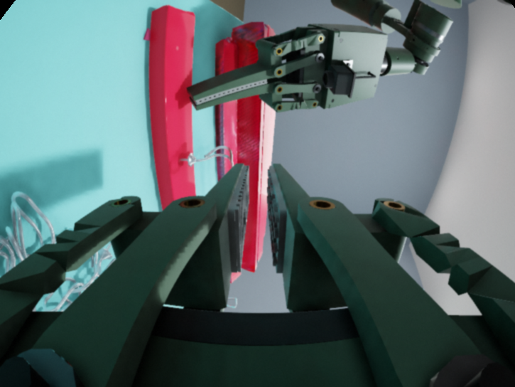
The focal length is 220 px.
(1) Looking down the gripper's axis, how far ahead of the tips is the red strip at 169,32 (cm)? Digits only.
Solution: 3.9
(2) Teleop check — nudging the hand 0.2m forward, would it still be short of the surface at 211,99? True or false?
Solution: false
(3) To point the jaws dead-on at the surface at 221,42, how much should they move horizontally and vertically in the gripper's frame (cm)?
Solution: 4.4 left; 13.9 up
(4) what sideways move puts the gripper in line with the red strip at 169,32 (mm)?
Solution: 67 left
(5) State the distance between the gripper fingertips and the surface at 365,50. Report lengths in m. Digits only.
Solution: 0.203
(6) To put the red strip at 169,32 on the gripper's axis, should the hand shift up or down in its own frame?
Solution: up
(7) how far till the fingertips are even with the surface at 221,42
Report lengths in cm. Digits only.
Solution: 14.4
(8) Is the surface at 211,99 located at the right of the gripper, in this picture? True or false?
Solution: false
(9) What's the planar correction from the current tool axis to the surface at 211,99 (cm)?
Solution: 3.9 left; 5.6 up
